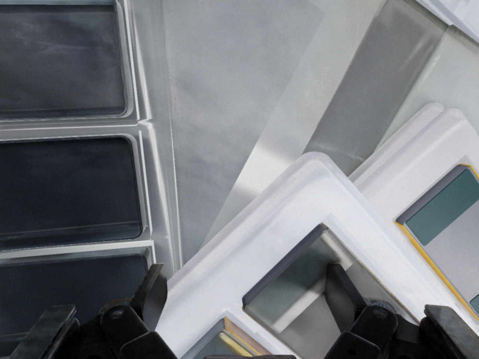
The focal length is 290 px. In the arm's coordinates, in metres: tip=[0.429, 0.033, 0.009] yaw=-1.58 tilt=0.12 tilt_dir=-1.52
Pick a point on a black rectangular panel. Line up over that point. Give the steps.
Black rectangular panel: at (86, 196)
Where the gripper would land: (235, 230)
Error right in the picture ≈ -0.103 m
Error up in the picture ≈ 0.032 m
Picture right, in the arm's axes = (cos(yaw), sin(yaw)) = (cos(-1.58), sin(-1.58)) = (-0.009, -1.000)
Picture up, in the arm's axes = (-sin(yaw), cos(yaw)) = (1.000, -0.009)
Move = error right * picture right + error up * picture up = -0.103 * (-0.009, -1.000) + 0.032 * (1.000, -0.009) = (0.033, 0.103) m
New position = tip + move = (0.429, 0.033) + (0.033, 0.103) = (0.462, 0.136) m
Length of the move = sqrt(0.033^2 + 0.103^2) = 0.108 m
Already lined up (within 0.02 m)? 0.108 >= 0.02, so no
